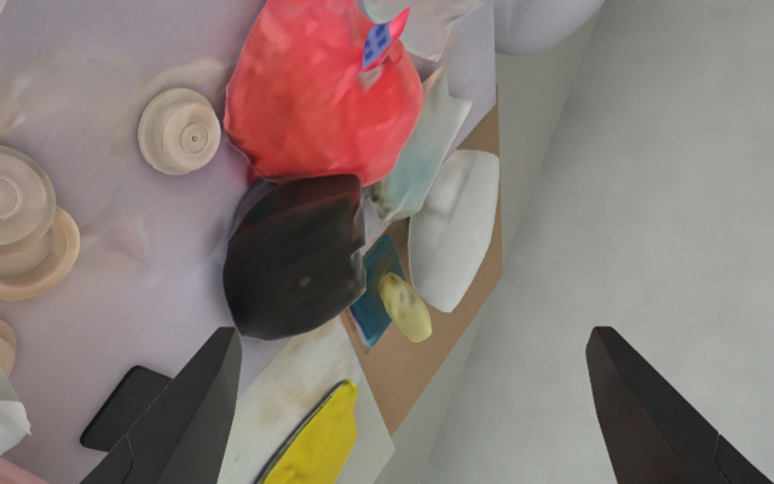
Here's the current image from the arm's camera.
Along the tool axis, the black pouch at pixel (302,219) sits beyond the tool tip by 336 mm.
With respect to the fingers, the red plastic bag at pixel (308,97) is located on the left.
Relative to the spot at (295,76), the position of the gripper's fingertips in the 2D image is lower.
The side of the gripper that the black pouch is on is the left.
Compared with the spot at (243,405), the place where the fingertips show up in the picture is higher.
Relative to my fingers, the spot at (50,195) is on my left.
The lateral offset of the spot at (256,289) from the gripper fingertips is 136 mm left.
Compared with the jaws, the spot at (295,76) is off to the left.
